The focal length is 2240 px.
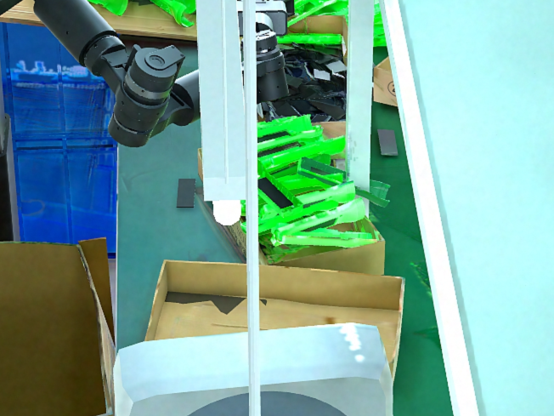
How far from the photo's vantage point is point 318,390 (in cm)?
296.0

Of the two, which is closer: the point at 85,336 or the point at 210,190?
the point at 210,190

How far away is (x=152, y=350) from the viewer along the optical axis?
2983mm

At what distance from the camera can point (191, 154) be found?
13.670 feet

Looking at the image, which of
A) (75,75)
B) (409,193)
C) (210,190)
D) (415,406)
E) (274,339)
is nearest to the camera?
(210,190)

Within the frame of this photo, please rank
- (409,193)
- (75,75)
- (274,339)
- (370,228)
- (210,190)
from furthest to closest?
(75,75) > (409,193) > (370,228) > (274,339) > (210,190)

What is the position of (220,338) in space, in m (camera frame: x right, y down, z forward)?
(-0.076, 0.174, 3.000)

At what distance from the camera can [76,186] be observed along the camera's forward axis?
5.051 m

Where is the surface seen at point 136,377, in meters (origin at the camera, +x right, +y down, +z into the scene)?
(-0.185, 0.222, 2.944)

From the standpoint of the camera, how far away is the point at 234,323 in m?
3.683

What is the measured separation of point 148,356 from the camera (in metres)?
2.973

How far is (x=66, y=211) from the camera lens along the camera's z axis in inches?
200.23

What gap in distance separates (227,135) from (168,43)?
2153 mm

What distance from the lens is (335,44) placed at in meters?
4.439

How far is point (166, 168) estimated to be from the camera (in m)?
4.128

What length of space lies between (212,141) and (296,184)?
1391mm

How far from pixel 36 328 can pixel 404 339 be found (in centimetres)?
68.8

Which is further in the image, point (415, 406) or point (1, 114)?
point (1, 114)

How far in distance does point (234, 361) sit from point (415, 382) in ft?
2.302

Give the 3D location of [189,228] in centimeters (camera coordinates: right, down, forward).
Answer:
(-15.5, 3.6, 396.2)

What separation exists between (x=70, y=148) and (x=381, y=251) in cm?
138.1

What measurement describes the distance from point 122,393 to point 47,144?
210.2 cm

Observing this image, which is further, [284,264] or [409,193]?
[409,193]
